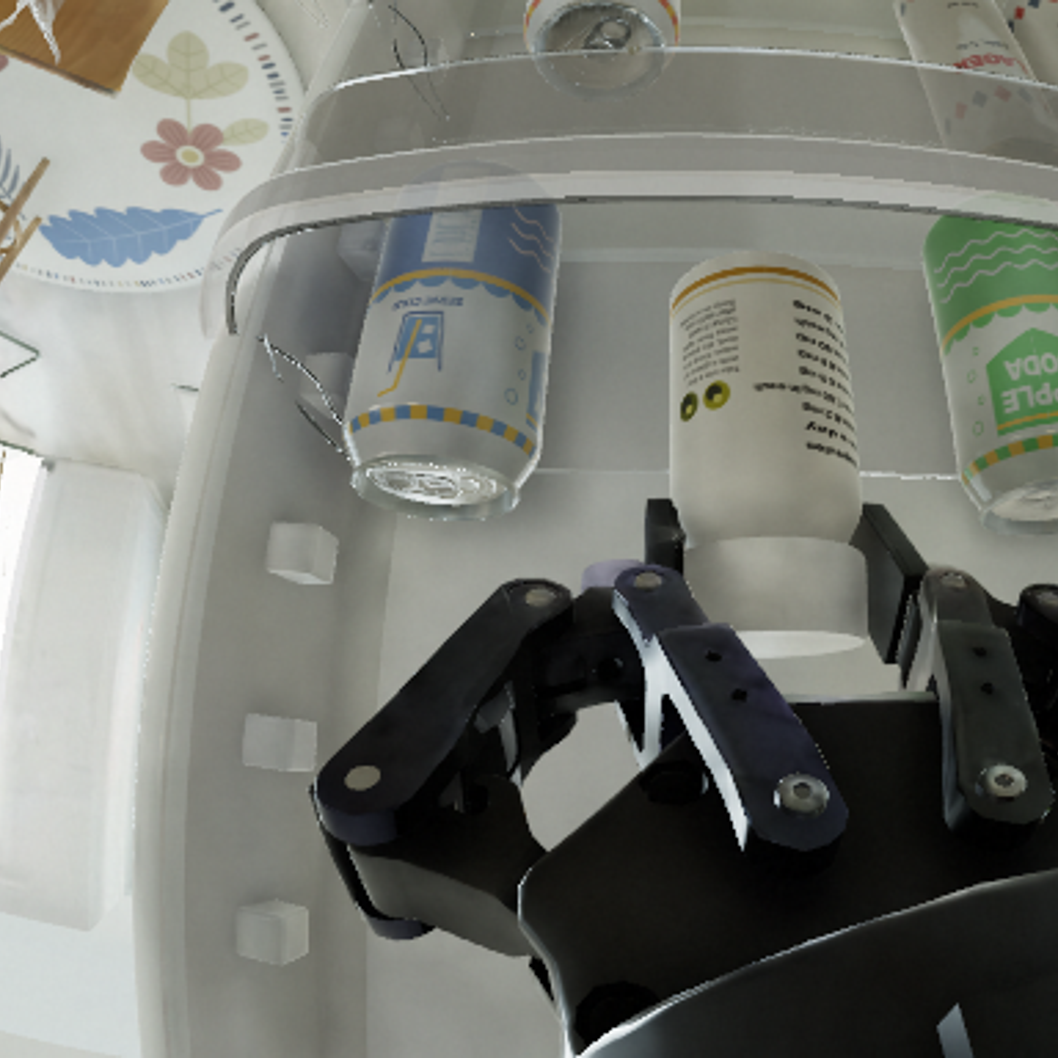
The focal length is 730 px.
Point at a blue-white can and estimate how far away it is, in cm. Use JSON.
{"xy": [444, 389], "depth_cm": 20.3}
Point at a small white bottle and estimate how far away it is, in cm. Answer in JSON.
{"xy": [778, 323], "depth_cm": 15.4}
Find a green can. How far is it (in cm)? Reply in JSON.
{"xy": [1029, 337], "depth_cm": 20.6}
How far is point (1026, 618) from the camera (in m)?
0.117
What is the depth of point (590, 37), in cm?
24.4
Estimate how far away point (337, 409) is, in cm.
24.2
